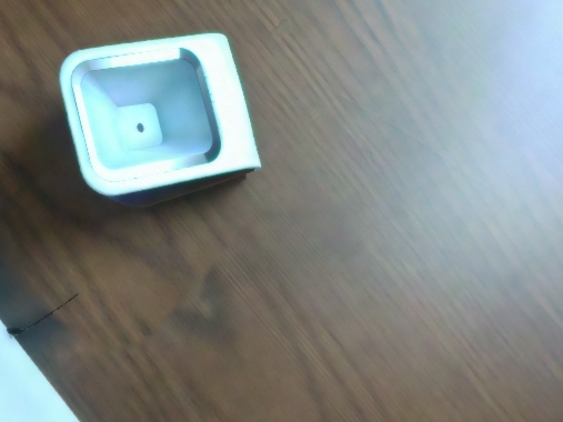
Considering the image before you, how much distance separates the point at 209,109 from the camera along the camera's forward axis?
479mm

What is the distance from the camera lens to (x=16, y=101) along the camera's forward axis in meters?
0.528

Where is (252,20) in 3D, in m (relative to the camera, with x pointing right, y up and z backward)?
(-0.020, 0.135, -0.553)

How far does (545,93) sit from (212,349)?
0.297m

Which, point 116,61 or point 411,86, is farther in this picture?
point 411,86

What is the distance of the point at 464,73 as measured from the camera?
56.9 cm

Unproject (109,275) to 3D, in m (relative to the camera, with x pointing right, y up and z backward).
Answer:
(-0.114, -0.042, -0.527)

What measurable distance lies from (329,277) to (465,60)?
0.605 ft

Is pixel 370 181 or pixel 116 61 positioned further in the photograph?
pixel 370 181

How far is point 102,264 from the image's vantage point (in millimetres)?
527

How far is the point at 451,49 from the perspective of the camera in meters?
0.569

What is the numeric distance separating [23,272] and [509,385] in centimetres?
33.2

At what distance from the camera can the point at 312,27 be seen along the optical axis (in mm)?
558

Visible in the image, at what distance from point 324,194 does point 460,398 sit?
0.162 meters

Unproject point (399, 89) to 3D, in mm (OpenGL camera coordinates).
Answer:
(83, 87, -562)

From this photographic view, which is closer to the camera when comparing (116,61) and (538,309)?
(116,61)

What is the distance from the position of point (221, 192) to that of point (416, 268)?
0.469 ft

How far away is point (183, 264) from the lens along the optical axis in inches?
21.01

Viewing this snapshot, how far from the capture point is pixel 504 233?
0.563 meters

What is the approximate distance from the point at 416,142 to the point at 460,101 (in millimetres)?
44

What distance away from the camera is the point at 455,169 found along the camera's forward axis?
1.846ft
